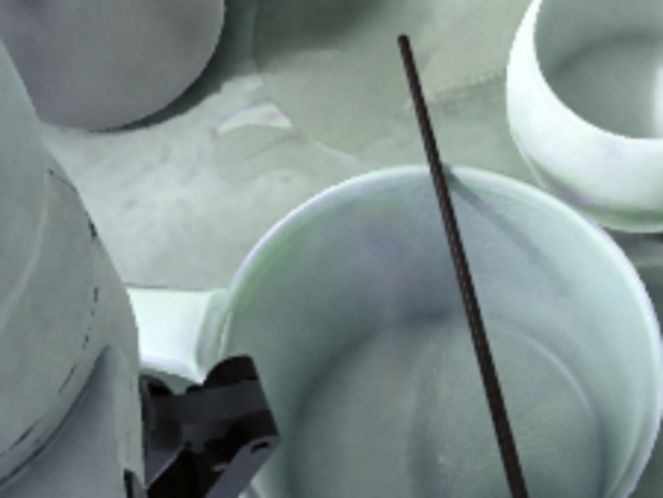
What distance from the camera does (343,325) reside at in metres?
0.70

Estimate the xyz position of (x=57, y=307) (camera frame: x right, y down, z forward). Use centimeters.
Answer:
(-5.1, 1.1, 33.4)

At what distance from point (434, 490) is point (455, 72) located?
0.606ft

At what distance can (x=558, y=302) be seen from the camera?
0.68 meters

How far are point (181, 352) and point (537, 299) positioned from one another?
152 mm

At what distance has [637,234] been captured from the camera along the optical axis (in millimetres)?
725

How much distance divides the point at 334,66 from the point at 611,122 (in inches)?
4.76

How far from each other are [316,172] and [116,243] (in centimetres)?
8.8

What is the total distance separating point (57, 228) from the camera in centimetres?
33.6

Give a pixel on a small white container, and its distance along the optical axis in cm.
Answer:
(629, 30), 75.4 cm

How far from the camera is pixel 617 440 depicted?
2.212 feet

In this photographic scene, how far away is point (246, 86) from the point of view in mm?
771

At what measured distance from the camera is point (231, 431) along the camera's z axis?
47.0cm

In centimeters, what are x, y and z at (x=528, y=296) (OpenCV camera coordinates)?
(7.6, 1.8, 69.0)

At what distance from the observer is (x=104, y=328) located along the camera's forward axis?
358 millimetres
